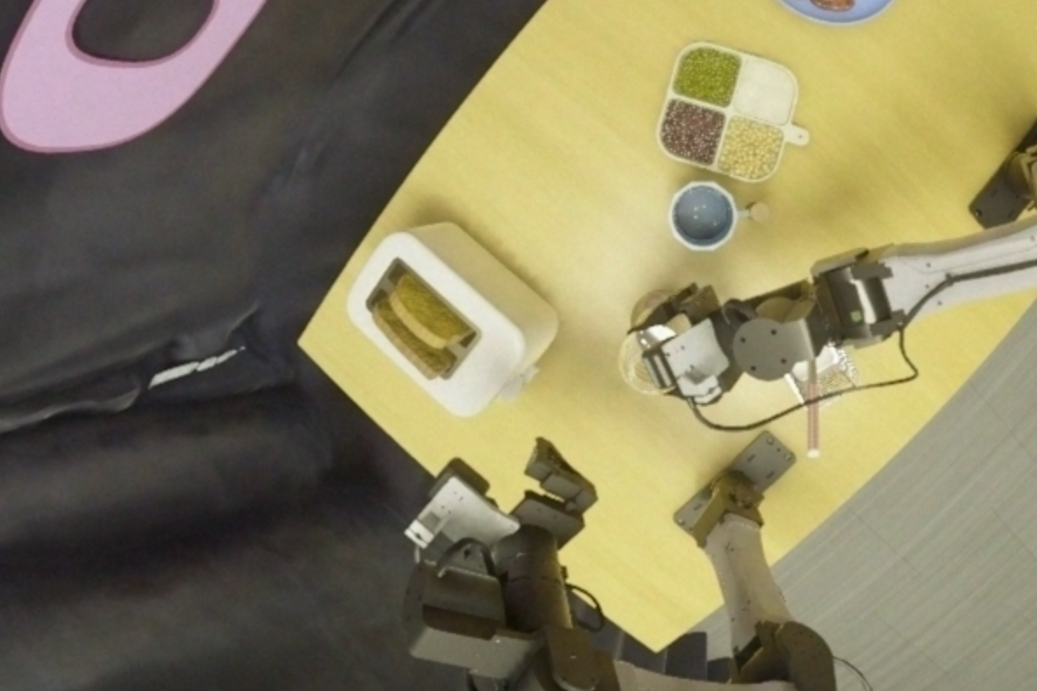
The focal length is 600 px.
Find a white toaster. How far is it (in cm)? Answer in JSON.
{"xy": [487, 362], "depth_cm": 69.9}
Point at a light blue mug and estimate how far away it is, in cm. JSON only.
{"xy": [699, 212], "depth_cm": 78.4}
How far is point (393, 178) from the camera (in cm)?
133.0
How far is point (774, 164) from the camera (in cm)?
74.1
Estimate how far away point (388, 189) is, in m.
1.330
